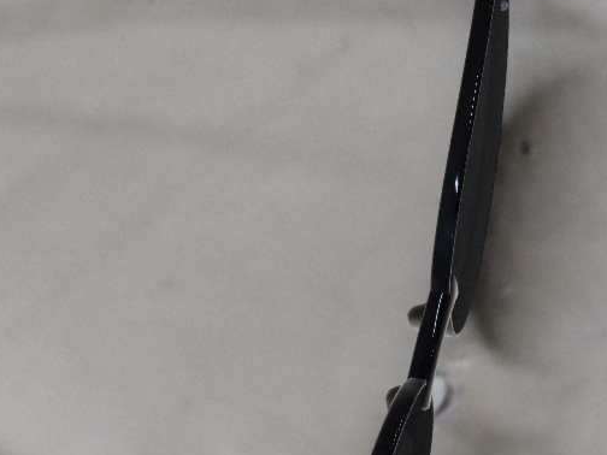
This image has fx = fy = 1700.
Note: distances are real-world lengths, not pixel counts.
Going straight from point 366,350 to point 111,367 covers 47 mm.
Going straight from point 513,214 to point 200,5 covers 78 mm.
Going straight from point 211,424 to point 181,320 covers 21 mm.
